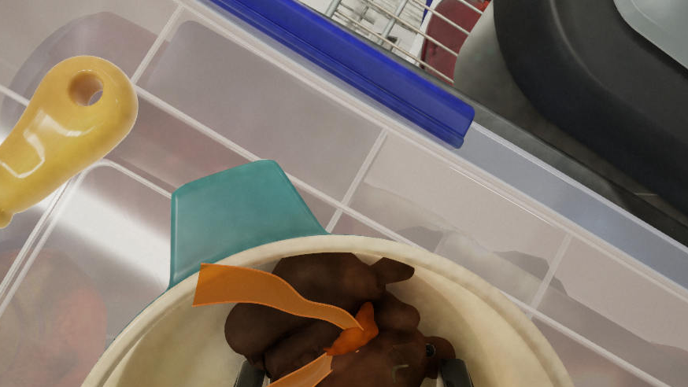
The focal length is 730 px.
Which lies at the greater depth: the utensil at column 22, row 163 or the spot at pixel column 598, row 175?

spot at pixel column 598, row 175

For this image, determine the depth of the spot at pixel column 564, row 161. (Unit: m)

0.306

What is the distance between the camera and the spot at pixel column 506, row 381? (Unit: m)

0.206

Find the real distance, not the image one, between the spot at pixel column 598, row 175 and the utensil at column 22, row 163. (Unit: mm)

225

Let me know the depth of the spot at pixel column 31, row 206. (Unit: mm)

203

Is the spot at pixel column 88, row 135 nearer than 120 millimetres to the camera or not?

no

